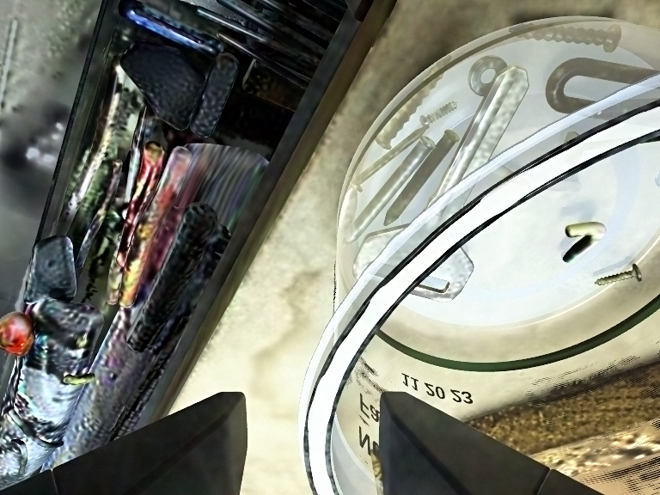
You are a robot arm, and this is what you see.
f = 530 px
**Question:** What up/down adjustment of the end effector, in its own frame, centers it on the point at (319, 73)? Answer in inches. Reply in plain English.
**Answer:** Should be 2.1 inches up.

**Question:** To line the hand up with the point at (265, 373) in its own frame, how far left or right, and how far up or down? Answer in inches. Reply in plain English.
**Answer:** Shift 0.7 inches left and 1.4 inches down.

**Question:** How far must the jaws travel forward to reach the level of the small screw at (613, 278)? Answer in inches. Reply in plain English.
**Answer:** Roughly 2.6 inches ahead of the tips.

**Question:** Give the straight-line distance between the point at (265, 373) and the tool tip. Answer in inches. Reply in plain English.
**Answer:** 3.3 inches in a straight line.

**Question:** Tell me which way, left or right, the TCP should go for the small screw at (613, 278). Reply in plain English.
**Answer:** I'd say right.

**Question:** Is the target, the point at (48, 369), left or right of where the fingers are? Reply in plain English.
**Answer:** Left, judging by the image.

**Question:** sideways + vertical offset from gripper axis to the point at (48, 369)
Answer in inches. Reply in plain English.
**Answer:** Shift 7.2 inches left and 5.1 inches down.

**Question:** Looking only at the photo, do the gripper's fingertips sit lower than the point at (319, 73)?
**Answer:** Yes.

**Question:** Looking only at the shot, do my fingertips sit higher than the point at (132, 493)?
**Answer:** Yes.

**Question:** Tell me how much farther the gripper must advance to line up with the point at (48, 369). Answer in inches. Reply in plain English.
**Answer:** About 9.3 inches, forward only.

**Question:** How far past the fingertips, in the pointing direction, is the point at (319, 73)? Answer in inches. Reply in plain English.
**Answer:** Still 4.6 inches.

